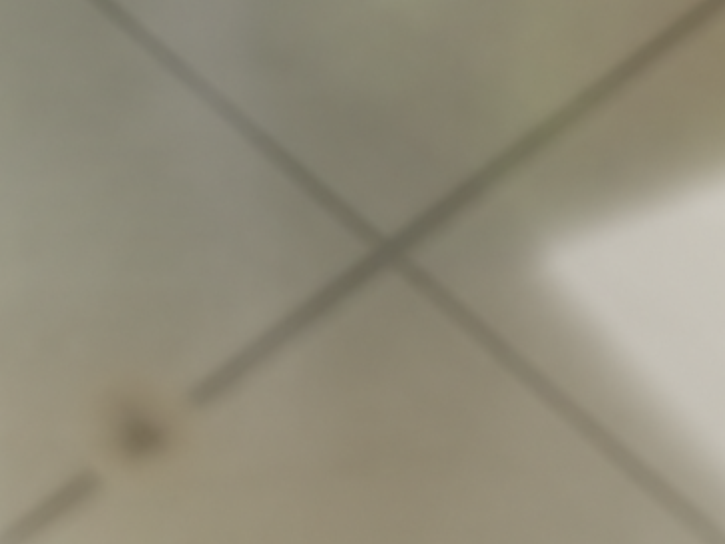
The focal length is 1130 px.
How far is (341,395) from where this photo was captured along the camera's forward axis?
326mm

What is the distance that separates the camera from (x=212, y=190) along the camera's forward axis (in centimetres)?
36.8

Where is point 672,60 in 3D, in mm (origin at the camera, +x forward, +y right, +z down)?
(399, 105, -71)

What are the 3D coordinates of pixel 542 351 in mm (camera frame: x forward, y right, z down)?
(334, 53, 24)

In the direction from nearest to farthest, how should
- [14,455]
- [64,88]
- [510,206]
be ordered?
1. [14,455]
2. [510,206]
3. [64,88]

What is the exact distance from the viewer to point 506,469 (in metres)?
0.313

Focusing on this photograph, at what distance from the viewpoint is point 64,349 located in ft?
1.098

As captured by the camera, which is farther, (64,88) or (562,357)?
(64,88)

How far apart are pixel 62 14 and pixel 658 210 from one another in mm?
220

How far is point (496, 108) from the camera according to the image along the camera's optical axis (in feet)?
1.270

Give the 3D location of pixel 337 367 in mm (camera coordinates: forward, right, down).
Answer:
(331, -7, 28)

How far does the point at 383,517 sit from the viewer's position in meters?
0.304

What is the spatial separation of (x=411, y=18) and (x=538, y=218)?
0.314 feet

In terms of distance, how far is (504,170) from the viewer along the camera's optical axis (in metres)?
0.372

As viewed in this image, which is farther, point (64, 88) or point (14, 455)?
point (64, 88)

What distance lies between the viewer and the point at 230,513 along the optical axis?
0.305m

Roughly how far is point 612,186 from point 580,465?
0.099 metres

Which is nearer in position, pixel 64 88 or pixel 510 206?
pixel 510 206

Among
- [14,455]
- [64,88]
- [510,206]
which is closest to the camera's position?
[14,455]

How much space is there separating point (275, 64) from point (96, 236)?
0.091m

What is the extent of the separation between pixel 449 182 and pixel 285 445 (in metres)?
0.106

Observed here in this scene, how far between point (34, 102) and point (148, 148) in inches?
1.83

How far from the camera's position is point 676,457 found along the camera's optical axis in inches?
12.39
